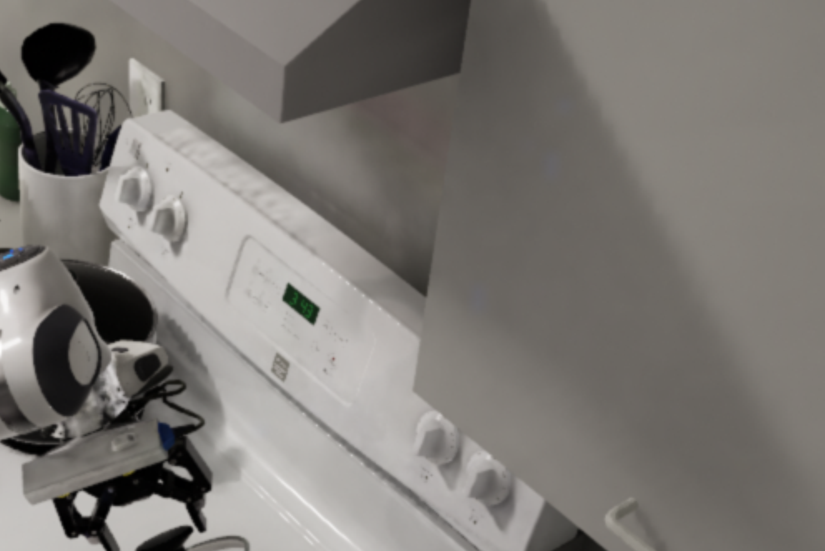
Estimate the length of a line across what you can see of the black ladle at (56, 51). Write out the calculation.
Actual size ≈ 9.0 cm
Edges: (28, 71), (88, 31)
Apparent size = √((88 − 28)² + (71 − 31)²) = 72 px
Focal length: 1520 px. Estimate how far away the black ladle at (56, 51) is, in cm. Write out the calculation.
Depth = focal length × actual size ÷ apparent size = 1520 × 9.0 ÷ 72 = 190.0 cm
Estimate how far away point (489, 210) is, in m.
1.06
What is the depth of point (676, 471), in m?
1.01
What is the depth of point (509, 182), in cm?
103.4
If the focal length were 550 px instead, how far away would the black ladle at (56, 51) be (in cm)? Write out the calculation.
Depth = focal length × actual size ÷ apparent size = 550 × 9.0 ÷ 72 = 68.8 cm
